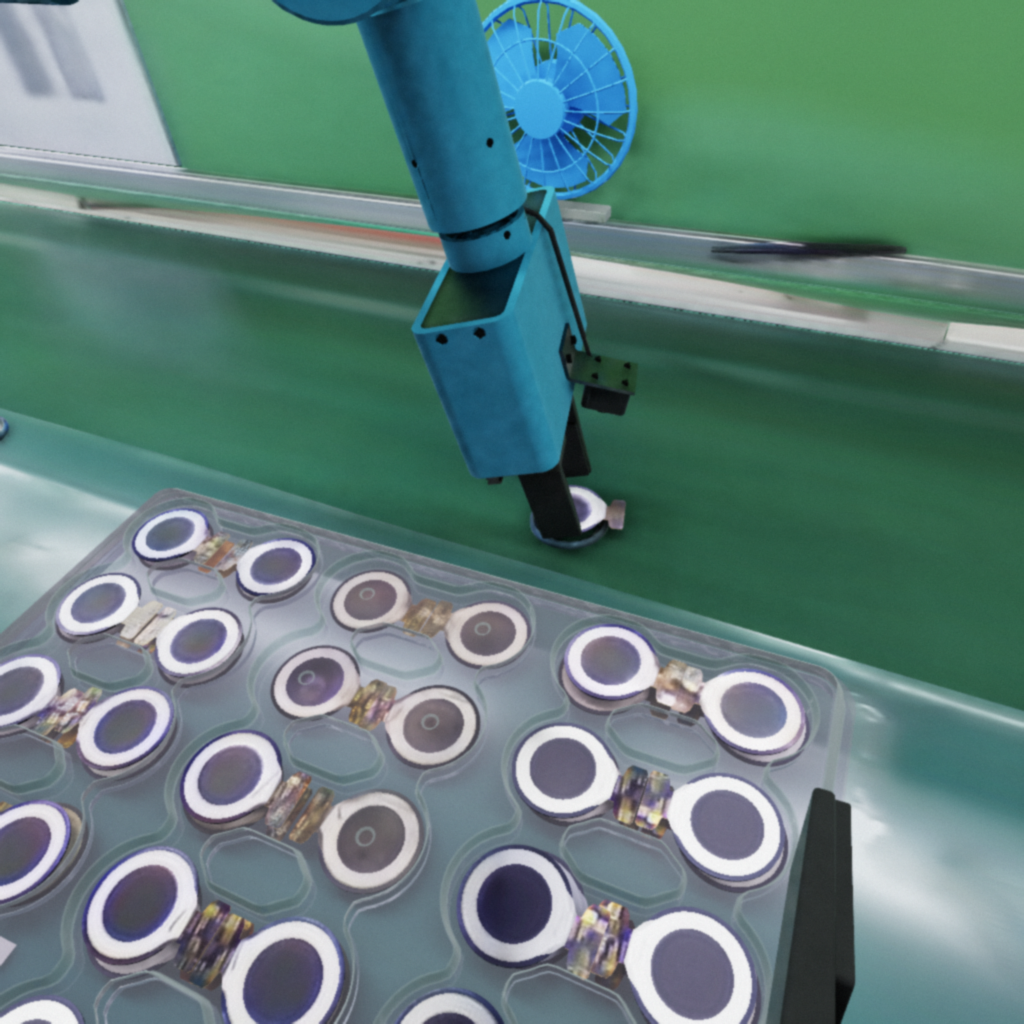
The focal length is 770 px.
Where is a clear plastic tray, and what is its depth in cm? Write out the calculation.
Pixel: (435, 651)
Opposite edges: (427, 558), (427, 992)
Size in pixels = 992 - 558 = 434 px
True size ≈ 20.2 cm
Distance from the camera = focal length * true size / size in pixels = 770 * 20.2 / 434 = 35.8 cm
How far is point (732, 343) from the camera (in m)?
0.622
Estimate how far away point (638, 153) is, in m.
0.622
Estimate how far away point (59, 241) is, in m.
0.874
